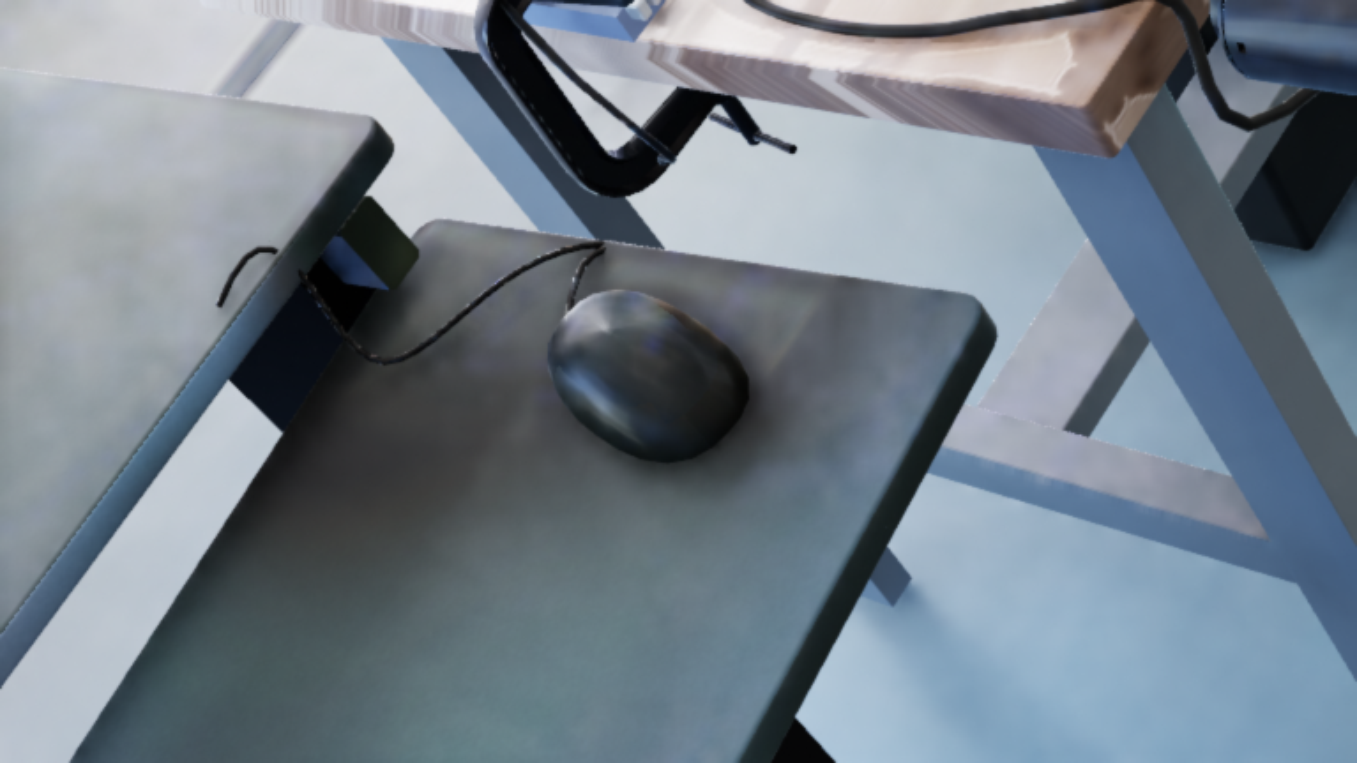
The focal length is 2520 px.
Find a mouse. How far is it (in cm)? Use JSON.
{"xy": [654, 362], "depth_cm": 104.1}
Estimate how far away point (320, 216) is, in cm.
116.2
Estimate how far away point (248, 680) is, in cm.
109.6
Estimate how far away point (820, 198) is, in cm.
252.9
